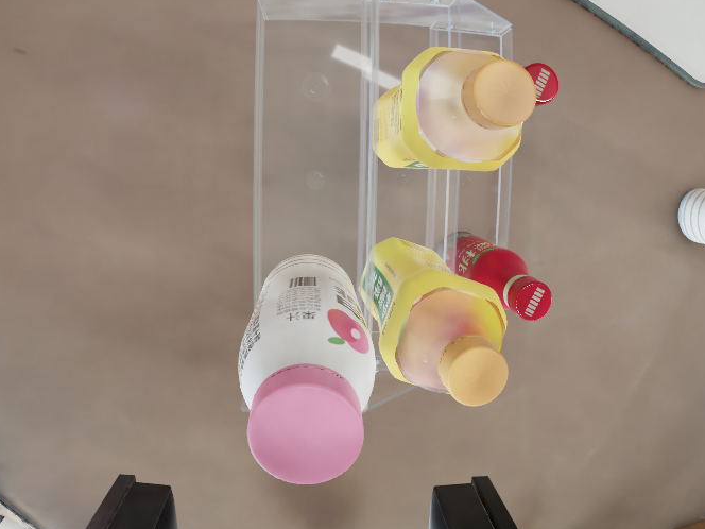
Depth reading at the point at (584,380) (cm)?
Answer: 56.1 cm
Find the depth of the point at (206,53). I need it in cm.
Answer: 47.0 cm
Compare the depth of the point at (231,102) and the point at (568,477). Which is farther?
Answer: the point at (568,477)
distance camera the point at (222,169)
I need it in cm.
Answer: 49.1 cm
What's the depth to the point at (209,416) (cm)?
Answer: 53.4 cm
